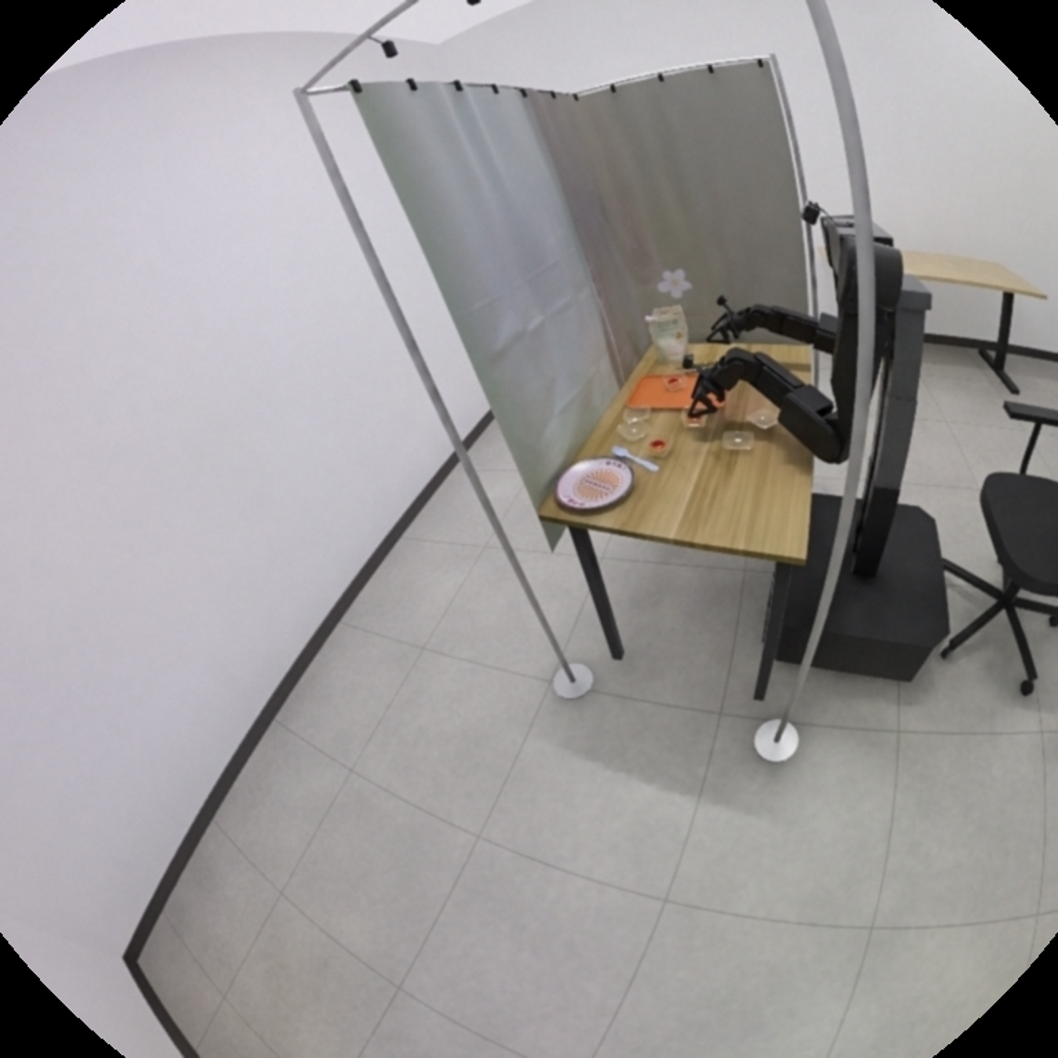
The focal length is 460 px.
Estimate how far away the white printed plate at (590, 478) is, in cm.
107.9
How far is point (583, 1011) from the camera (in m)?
0.712
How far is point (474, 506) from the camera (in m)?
2.500
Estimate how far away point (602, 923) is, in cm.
90.6
